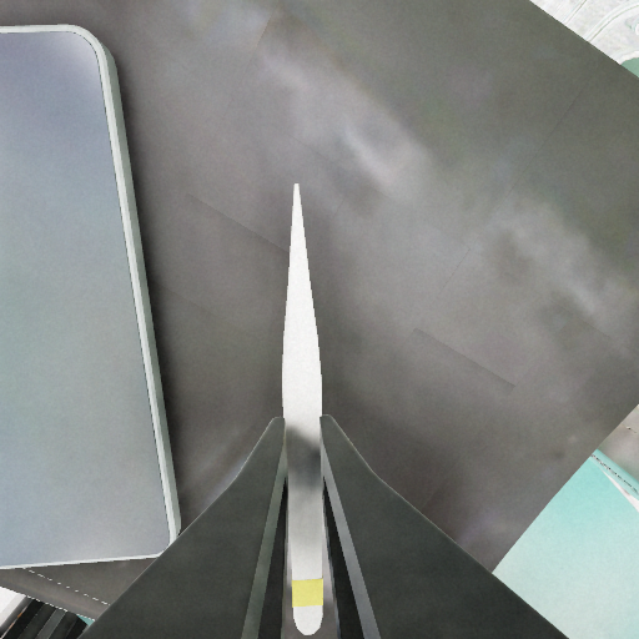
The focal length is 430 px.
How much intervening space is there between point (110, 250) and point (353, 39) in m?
0.094

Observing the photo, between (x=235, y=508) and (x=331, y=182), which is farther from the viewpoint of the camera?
(x=331, y=182)

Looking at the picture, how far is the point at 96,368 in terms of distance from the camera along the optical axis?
5.40 inches

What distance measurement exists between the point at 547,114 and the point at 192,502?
0.581ft

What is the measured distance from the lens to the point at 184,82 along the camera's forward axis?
127 mm

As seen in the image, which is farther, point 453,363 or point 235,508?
point 453,363

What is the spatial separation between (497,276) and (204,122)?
0.345 feet

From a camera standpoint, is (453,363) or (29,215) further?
(453,363)

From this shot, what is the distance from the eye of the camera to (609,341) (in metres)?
0.149

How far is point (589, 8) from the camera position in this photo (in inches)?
6.10

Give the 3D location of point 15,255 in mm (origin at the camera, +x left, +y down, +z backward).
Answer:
(90, -19, -128)

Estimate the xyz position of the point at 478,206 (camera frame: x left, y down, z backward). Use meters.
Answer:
(-0.050, -0.036, -0.136)

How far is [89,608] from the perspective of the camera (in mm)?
175

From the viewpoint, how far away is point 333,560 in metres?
0.091

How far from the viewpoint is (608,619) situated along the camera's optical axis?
0.875 ft

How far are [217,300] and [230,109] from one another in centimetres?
5.9

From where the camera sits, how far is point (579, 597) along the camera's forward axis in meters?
0.264
